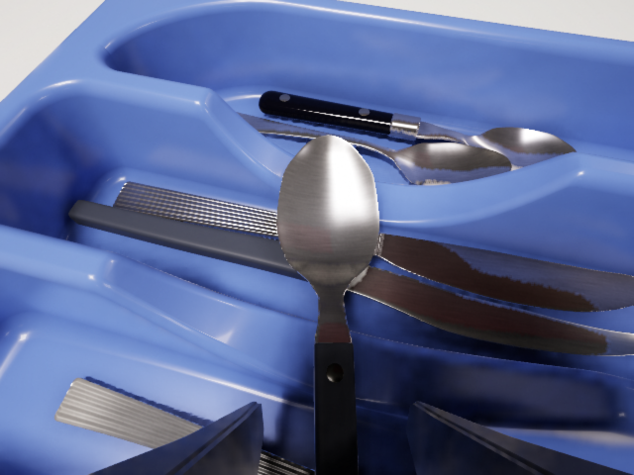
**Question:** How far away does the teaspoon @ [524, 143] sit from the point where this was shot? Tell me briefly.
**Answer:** I'd estimate 162 mm.

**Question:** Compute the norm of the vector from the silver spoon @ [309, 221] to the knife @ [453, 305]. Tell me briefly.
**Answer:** ~61 mm

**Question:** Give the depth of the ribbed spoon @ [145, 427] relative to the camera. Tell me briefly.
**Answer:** About 106 mm from the camera.

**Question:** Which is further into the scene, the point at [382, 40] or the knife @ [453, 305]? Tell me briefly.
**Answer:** The point at [382, 40] is the farther one.

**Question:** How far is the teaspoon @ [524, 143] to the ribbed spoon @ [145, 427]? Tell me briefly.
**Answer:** approx 190 mm

